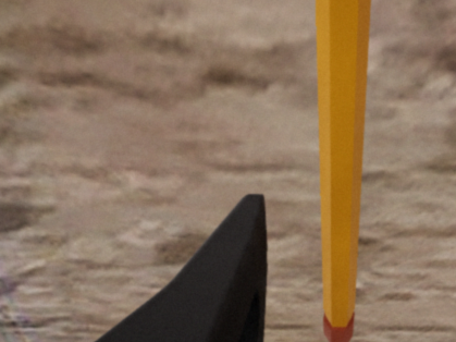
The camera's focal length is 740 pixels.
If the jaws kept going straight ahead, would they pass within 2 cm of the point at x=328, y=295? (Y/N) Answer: N
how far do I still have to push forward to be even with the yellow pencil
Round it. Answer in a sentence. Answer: It's 1 cm.
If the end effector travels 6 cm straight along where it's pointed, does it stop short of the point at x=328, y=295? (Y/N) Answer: N
